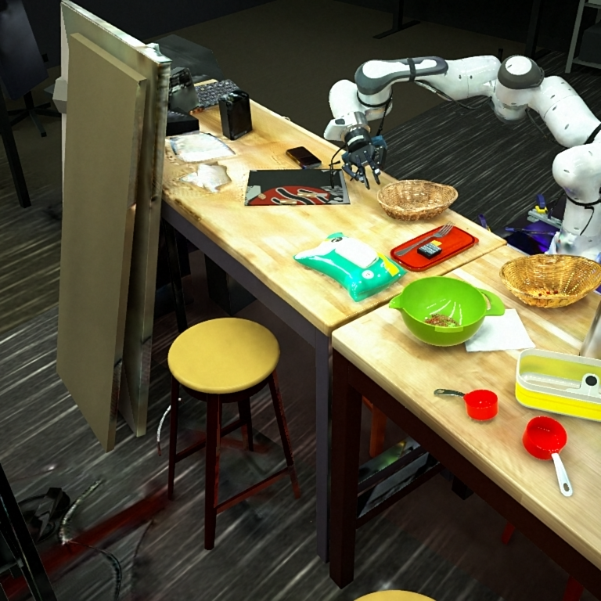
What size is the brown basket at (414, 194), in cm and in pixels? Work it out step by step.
Actual size: about 20.9 cm
Opposite edges: (378, 200), (454, 200)
Apparent size = 454 - 378 = 76 px
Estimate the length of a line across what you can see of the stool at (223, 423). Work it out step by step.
Actual size: about 58.0 cm
Opposite edges: (208, 320), (235, 504)
Apparent size = sqrt((235 - 208)^2 + (504 - 320)^2) = 186 px
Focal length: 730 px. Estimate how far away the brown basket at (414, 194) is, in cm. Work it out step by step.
Distance from the camera = focal length * actual size / apparent size = 730 * 20.9 / 76 = 200.7 cm
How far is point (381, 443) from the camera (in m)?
2.54
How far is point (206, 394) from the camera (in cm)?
198.5
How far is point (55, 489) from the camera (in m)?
2.34
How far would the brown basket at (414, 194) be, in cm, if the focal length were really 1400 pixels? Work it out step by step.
Distance from the camera = focal length * actual size / apparent size = 1400 * 20.9 / 76 = 385.0 cm
